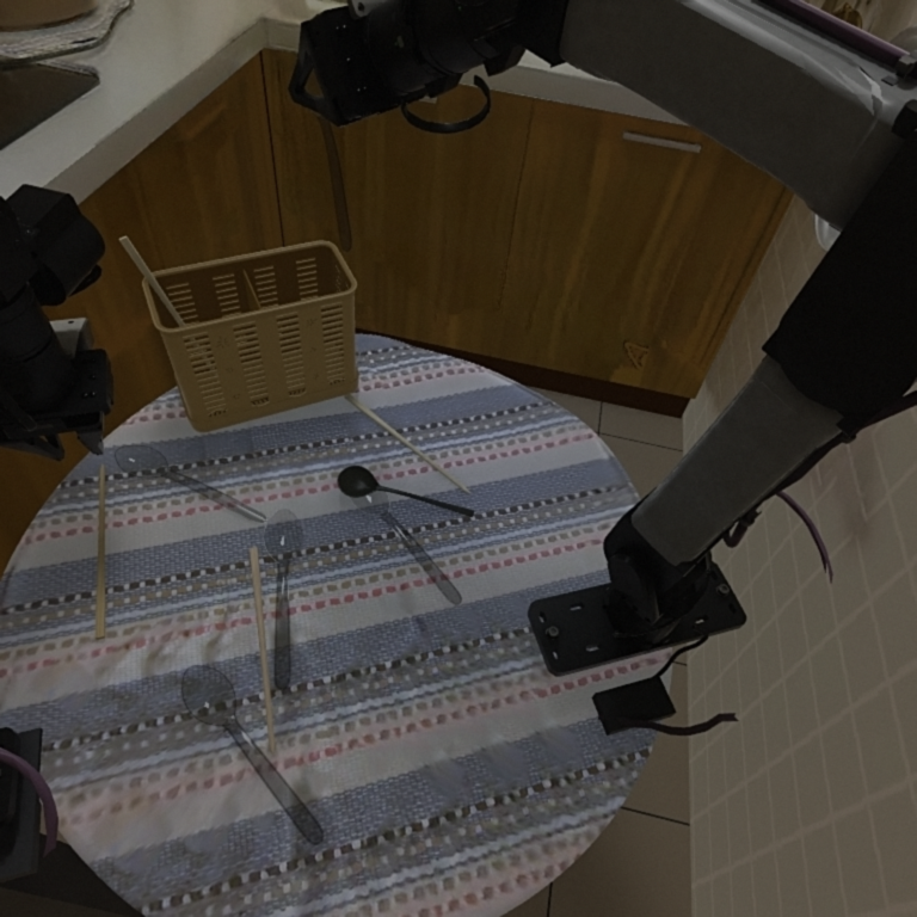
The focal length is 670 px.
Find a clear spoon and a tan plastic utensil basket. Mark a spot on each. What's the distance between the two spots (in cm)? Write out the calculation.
Clear spoon: pixel (203, 690), depth ≈ 57.7 cm
Tan plastic utensil basket: pixel (281, 376), depth ≈ 73.2 cm
Offset in the image plane ≈ 28.9 cm
Depth offset = 73.2 − 57.7 = 15.5 cm
Distance = √(offset in the image plane² + depth offset²) = √(28.9² + 15.5²) = 32.8 cm
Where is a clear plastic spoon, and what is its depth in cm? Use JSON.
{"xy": [276, 542], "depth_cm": 67.0}
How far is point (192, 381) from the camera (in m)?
0.684
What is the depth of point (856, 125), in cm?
27.6
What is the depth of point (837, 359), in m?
0.313
